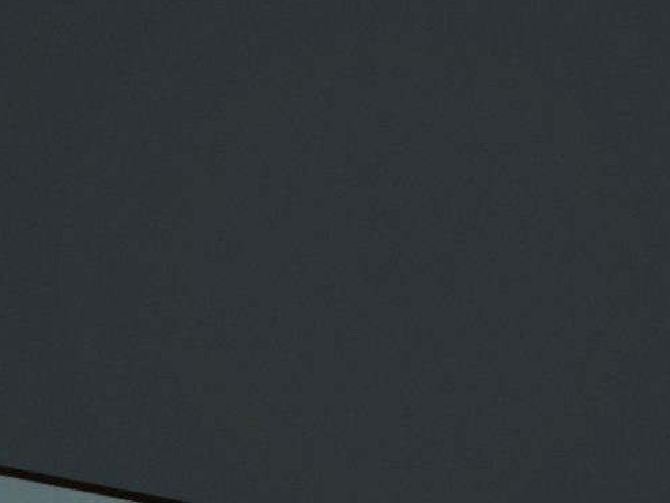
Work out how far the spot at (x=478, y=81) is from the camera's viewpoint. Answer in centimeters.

131 centimeters

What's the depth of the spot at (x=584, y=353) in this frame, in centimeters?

143 centimeters

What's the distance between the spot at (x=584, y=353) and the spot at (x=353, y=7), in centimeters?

48 centimeters

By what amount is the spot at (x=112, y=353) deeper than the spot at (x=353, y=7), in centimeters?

35 centimeters

